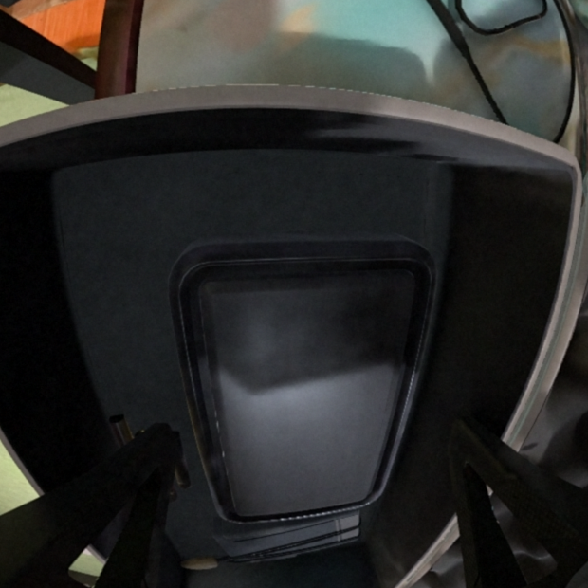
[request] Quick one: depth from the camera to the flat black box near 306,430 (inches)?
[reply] 4.4
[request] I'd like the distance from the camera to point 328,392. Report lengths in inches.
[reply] 4.2
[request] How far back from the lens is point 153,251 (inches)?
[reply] 3.9
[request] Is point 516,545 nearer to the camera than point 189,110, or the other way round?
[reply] point 189,110
